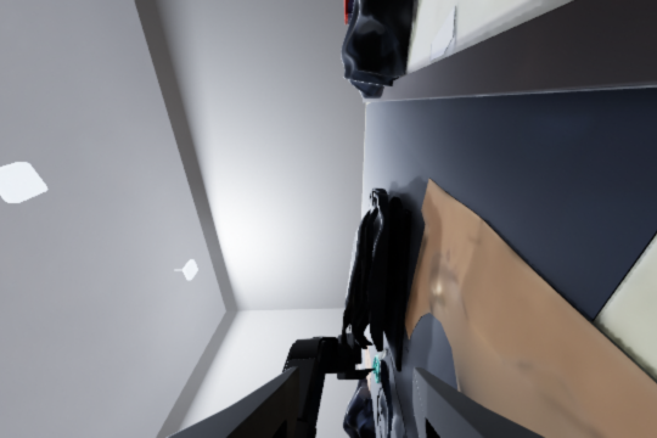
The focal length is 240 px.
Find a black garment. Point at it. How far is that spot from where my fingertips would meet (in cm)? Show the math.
Where the fingertips would meet: pixel (356, 385), depth ≈ 8.2 cm
Black garment: pixel (385, 59), depth ≈ 43.6 cm
Forward = object depth - fingertip depth = 43.6 - 8.2 = 35.4 cm
Right of the fingertips ≈ 5.3 cm
Down from the fingertips ≈ -35.3 cm
Distance = √(forward² + right² + down²) = √(35.4² + 5.3² + (-35.3)²) = 50.3 cm
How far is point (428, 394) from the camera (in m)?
0.06
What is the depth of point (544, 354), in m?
0.13
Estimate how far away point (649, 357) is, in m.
0.09
